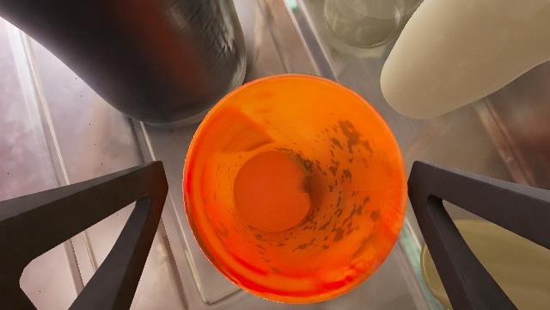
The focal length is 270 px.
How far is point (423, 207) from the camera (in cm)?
9.9
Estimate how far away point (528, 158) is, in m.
0.196
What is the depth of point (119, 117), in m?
0.216
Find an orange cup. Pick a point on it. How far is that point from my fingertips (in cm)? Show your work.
Where the fingertips would meet: at (287, 174), depth ≈ 10.9 cm
Orange cup: at (274, 212), depth ≈ 20.3 cm
Forward = object depth − fingertip depth = 20.3 − 10.9 = 9.4 cm
Right of the fingertips ≈ -0.5 cm
Down from the fingertips ≈ 3.6 cm
Straight-line distance = √(forward² + right² + down²) = √(9.4² + (-0.5)² + 3.6²) = 10.1 cm
